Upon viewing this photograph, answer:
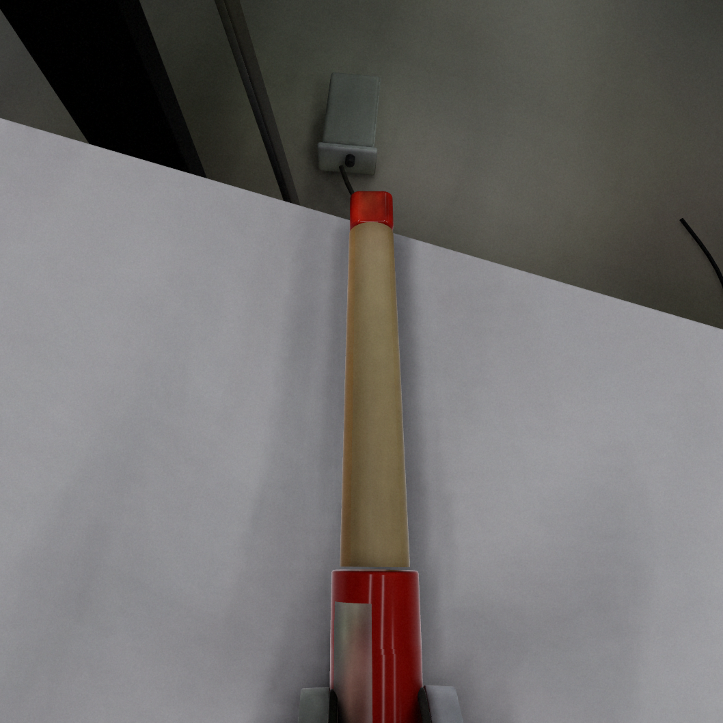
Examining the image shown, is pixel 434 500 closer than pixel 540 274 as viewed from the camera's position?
Yes

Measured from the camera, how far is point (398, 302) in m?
0.14

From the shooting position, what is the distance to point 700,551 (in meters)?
0.13

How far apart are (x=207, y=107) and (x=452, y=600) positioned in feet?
3.73

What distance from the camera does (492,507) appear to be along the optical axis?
126 millimetres

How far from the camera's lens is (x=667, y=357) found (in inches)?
5.47

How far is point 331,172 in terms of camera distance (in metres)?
1.01

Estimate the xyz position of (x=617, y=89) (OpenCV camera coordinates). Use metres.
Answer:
(0.545, -0.579, 1.096)

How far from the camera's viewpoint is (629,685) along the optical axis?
11.7 centimetres

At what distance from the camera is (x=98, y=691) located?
0.11m

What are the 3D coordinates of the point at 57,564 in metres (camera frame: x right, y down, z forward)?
(-0.069, 0.046, 0.119)

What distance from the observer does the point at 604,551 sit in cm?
12.5

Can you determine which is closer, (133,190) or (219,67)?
(133,190)

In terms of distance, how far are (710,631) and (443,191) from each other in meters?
0.97

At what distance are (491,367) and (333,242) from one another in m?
0.06

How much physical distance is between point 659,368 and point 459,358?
52 mm

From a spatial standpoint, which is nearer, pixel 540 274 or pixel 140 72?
pixel 140 72
